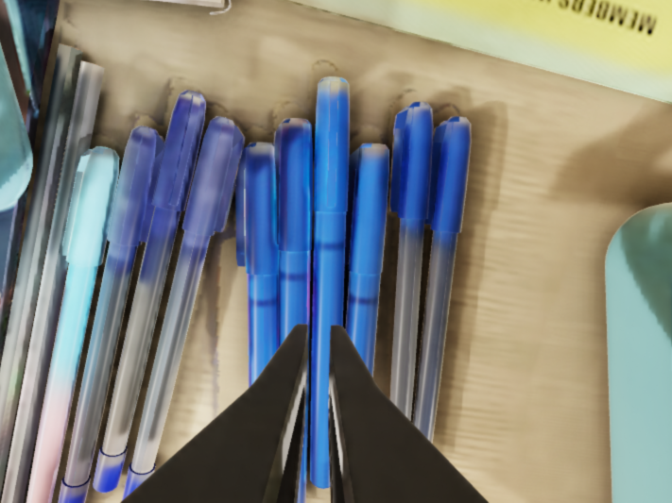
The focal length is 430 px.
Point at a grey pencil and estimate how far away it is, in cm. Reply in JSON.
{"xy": [80, 119], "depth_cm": 14.8}
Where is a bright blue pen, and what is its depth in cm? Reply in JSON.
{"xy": [266, 254], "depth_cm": 15.2}
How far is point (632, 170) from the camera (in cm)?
17.0
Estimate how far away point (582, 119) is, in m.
0.166
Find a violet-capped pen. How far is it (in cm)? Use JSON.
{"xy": [162, 219], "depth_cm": 15.1}
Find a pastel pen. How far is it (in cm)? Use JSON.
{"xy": [77, 319], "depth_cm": 15.4}
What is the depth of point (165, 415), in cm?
16.3
